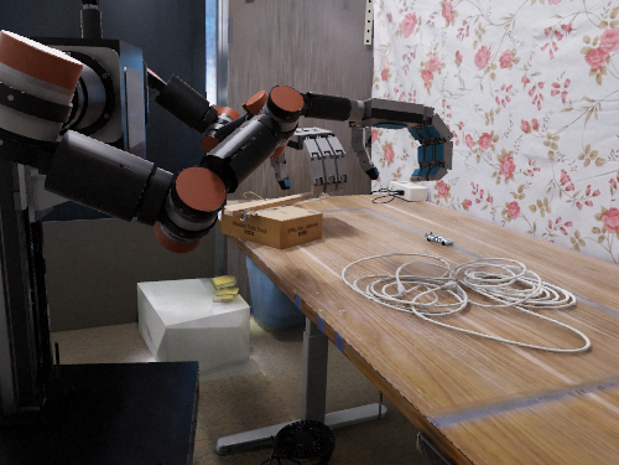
straight-line distance the point at (342, 257) to the wooden bar near (239, 210):
0.26 meters
lens-to-white block near (187, 332) distance:
2.36 meters
farther from viewpoint the white power strip near (411, 190) vs the wooden bar near (239, 210):
The white power strip
the point at (104, 17) depth value:
2.54 meters
distance camera to the point at (93, 306):
2.83 meters
